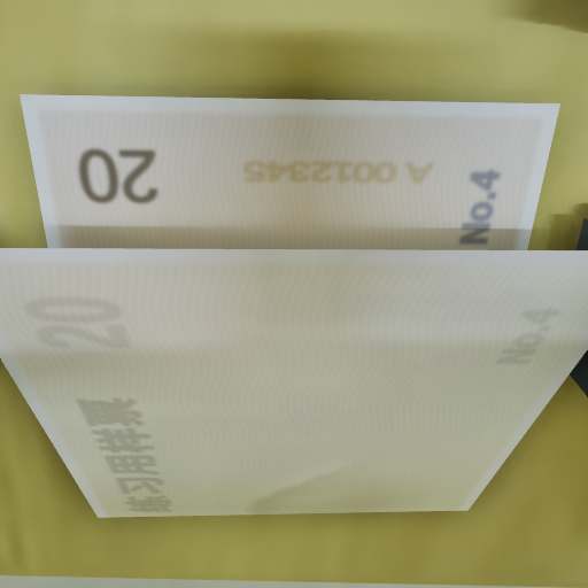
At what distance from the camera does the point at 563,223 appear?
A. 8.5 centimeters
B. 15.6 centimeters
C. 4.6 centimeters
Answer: A. 8.5 centimeters
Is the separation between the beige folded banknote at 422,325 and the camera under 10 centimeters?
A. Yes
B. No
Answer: A. Yes
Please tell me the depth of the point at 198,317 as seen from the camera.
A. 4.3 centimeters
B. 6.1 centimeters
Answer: B. 6.1 centimeters
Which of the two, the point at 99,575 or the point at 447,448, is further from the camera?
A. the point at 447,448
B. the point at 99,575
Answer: B. the point at 99,575
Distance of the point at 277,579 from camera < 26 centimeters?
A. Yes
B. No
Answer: A. Yes
